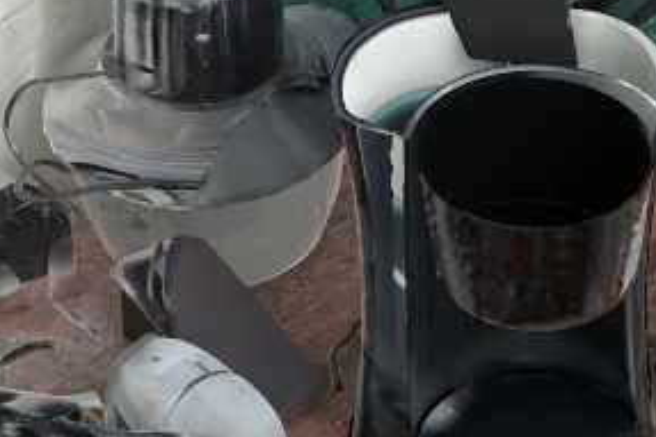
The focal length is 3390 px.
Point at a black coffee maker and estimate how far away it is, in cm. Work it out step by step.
Position in the image: (504, 88)
Endpoints: (361, 275), (646, 278)
Apparent size = sqrt((646 - 361)**2 + (278 - 275)**2) = 285 px
True size ~ 16.1 cm
Distance from the camera = focal length * true size / apparent size = 3390 * 16.1 / 285 = 191.5 cm
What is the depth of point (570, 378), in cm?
201.2
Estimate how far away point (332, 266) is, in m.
2.15
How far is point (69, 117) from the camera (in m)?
2.10
